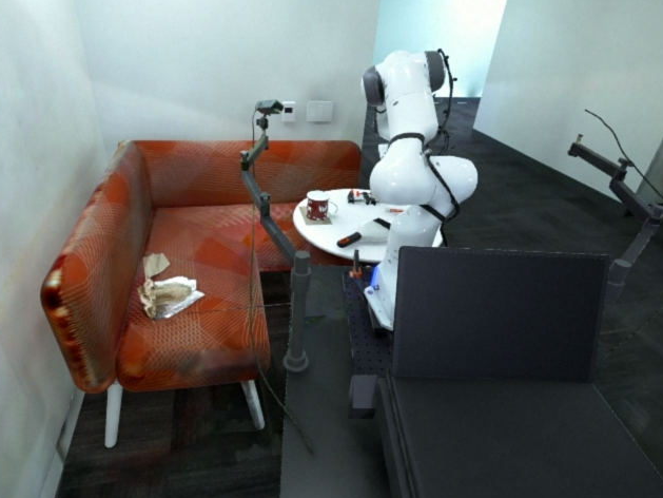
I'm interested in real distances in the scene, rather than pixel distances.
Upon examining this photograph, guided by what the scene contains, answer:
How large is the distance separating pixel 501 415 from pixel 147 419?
4.773 ft

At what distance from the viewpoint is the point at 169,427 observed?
1.62 m

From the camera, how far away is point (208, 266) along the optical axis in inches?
70.63

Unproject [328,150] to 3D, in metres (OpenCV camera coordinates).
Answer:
(-0.020, -0.547, 2.340)

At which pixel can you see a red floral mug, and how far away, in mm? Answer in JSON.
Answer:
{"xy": [318, 200], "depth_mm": 1616}

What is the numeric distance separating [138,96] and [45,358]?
1500 mm

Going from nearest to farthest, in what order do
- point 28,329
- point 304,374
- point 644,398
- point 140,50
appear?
1. point 304,374
2. point 28,329
3. point 644,398
4. point 140,50

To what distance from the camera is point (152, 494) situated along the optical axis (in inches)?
54.78

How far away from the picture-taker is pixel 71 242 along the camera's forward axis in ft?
4.18

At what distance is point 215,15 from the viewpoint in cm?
216.1

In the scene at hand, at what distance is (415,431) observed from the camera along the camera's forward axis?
65.5 centimetres

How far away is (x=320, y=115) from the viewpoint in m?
2.55

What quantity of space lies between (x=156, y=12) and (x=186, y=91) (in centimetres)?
39.1

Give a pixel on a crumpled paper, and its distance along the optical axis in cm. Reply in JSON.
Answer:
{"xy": [158, 297], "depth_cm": 158.0}

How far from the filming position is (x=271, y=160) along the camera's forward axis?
227.7cm

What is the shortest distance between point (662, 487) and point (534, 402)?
0.18 meters

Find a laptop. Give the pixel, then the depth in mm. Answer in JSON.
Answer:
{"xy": [463, 337], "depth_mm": 747}

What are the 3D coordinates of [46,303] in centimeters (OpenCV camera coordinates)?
(-78.9, 15.1, 110.5)

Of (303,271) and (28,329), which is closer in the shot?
(303,271)

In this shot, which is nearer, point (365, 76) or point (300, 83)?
point (365, 76)
